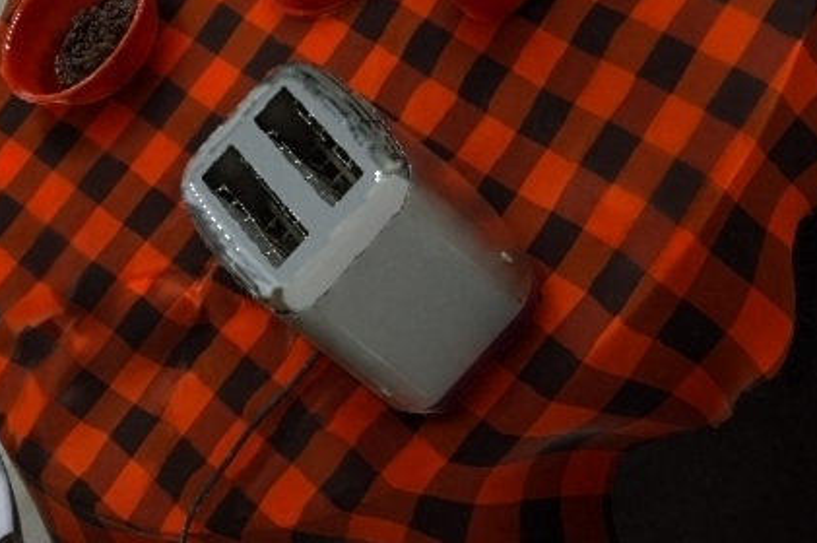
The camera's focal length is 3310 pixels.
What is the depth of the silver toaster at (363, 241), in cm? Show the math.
Physical size: about 27.1 cm
Edge pixels: (219, 126), (502, 352)
Apparent size = sqrt((502 - 219)^2 + (352 - 126)^2) = 362 px
Distance = focal length * physical size / apparent size = 3310 * 27.1 / 362 = 247.8 cm
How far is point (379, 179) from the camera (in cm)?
236.2
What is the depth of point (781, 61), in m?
2.46
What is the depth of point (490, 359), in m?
2.45
